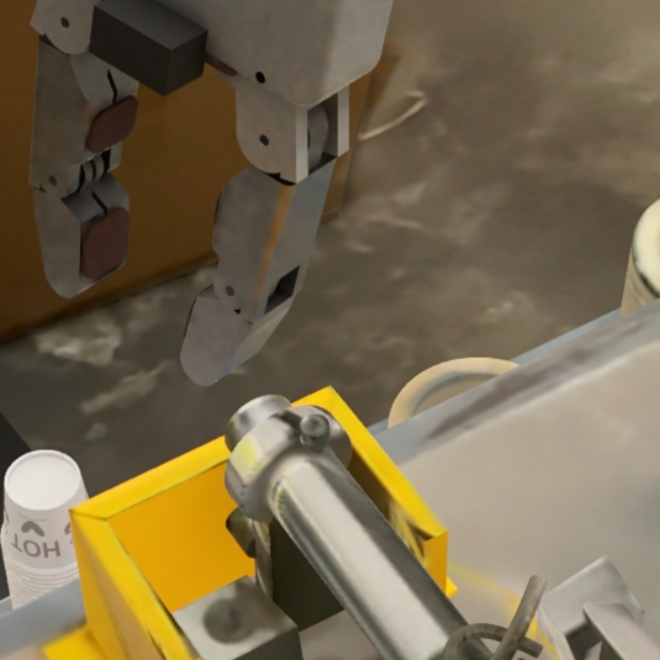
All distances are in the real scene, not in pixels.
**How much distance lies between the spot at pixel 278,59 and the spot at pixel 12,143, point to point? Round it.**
150cm

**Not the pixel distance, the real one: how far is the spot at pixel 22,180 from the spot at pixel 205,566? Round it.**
144cm

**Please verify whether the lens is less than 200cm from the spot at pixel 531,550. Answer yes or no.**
Yes

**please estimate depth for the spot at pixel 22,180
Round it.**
226cm

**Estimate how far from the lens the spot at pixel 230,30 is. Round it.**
84cm

